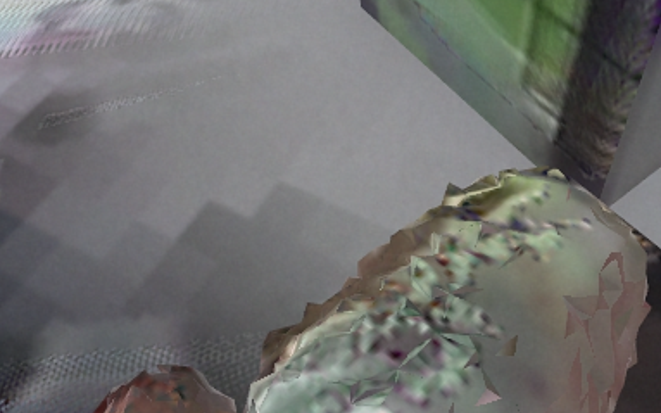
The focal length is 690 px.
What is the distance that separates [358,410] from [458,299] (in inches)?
1.44

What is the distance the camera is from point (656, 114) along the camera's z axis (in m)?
0.239

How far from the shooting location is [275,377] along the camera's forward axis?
0.164m

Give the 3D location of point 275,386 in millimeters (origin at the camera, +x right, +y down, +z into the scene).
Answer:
(-12, 40, 160)

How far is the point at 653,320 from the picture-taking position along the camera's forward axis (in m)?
0.226

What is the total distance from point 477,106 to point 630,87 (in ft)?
0.326

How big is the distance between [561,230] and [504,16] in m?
0.109

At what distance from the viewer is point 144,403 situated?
187 millimetres

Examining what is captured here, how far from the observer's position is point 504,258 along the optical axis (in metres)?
0.173

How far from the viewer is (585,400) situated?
0.538 feet

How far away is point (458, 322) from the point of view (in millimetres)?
163

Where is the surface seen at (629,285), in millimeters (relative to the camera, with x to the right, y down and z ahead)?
(82, 22, 183)

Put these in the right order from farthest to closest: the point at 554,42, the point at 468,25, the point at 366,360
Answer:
1. the point at 468,25
2. the point at 554,42
3. the point at 366,360

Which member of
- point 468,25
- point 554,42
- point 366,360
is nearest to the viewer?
point 366,360

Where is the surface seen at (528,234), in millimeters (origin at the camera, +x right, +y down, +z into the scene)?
(53, 7, 179)

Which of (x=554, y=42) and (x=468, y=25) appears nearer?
(x=554, y=42)

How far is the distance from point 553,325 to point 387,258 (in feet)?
0.159

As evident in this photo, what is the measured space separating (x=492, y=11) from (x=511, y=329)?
145 millimetres

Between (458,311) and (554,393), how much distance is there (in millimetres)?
28

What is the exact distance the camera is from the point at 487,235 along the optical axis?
18.1 centimetres

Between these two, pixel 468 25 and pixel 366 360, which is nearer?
pixel 366 360

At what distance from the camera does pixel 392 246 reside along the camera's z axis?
0.639ft
